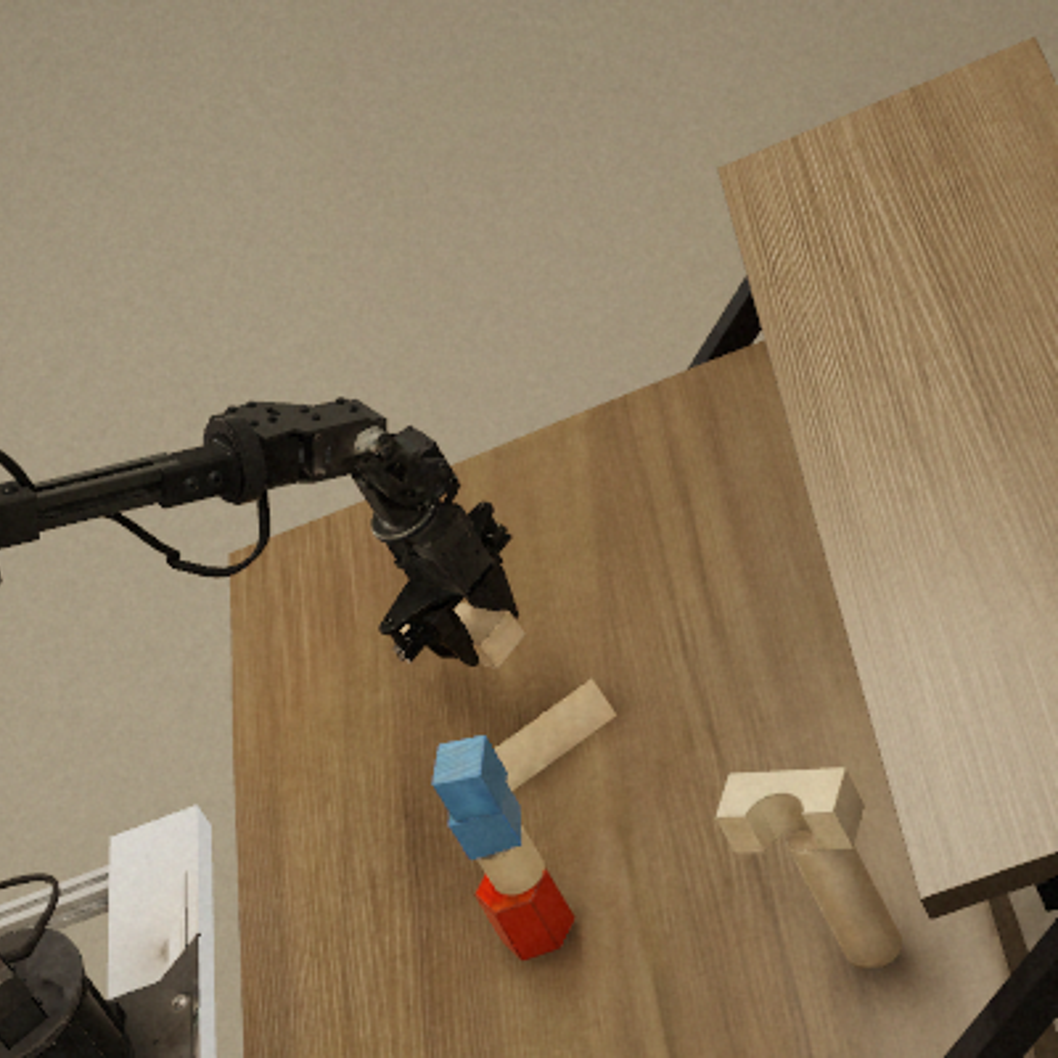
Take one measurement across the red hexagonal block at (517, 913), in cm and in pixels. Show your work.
True size ≈ 4.0 cm
Endpoints: (493, 928), (558, 889)
Size in the image = √((558 - 493)² + (928 - 889)²) = 76 px
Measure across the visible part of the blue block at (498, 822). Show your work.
True size ≈ 3.9 cm
Endpoints: (460, 844), (520, 810)
Size in the image = √((520 - 460)² + (844 - 810)²) = 69 px
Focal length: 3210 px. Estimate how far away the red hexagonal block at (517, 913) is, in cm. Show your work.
Distance from the camera = focal length × true size / size in the image = 3210 × 4.0 / 76 = 168.9 cm
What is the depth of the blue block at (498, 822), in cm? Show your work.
Distance from the camera = focal length × true size / size in the image = 3210 × 3.9 / 69 = 181.4 cm
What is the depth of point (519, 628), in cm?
184.8
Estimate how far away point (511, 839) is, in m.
1.687
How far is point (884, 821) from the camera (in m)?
1.683
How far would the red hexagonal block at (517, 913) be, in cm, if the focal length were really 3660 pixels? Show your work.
Distance from the camera = focal length × true size / size in the image = 3660 × 4.0 / 76 = 192.6 cm
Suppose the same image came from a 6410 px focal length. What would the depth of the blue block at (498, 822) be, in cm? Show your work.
Distance from the camera = focal length × true size / size in the image = 6410 × 3.9 / 69 = 362.3 cm
